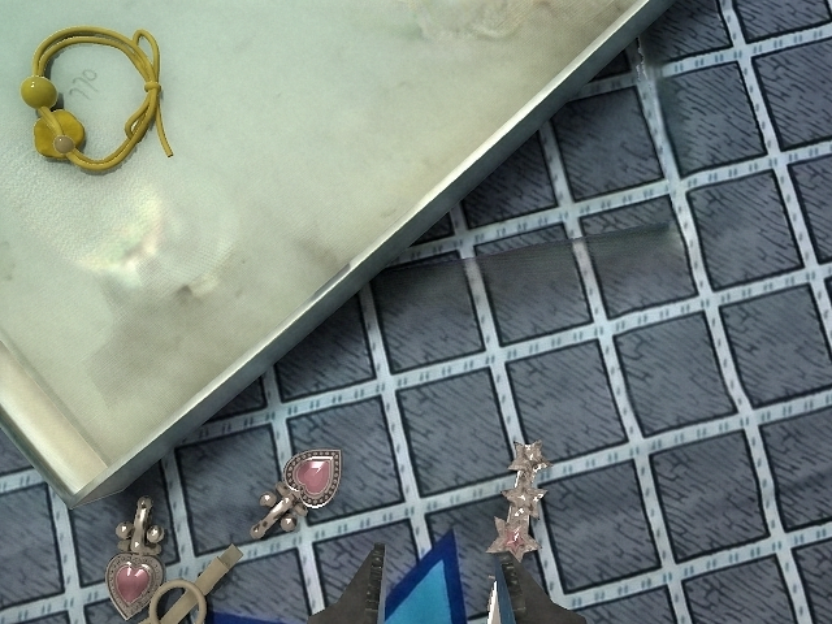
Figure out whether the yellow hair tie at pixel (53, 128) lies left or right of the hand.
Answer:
Left.
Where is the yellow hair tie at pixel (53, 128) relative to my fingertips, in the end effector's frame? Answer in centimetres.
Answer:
Left by 13 cm, up by 11 cm and forward by 9 cm.
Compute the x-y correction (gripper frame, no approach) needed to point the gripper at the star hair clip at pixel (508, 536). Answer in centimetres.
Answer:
Right by 2 cm and down by 2 cm.
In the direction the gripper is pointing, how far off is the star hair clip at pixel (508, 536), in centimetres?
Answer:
5 cm.
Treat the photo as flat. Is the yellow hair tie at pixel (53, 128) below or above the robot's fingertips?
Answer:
Above.
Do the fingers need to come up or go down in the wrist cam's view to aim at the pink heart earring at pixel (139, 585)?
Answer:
Down.
